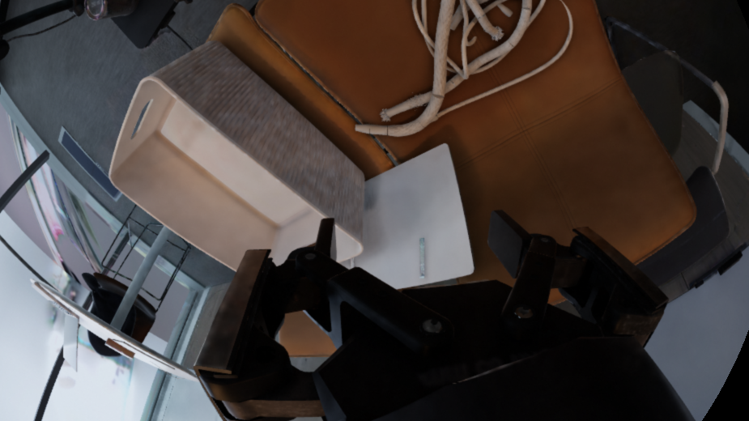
Going 40 centimetres along the direction the fingers point: short of pixel (429,66) still?
a: No
b: Yes

a

how much to nudge the hand left or right for the long white cord @ (459,104)
a: 13.4 centimetres right
b: 13.4 centimetres left

a

Tell me if pixel (429,66) is further right than the fingers.
a: No
b: Yes

b

Would a 71 centimetres advance of the TCP along its approach vector fall short of the long white cord @ (459,104)?
a: Yes
b: No

b

As seen by the hand camera, should the hand move up or down to line up on the long white cord @ (459,104)?
a: up
b: down

a

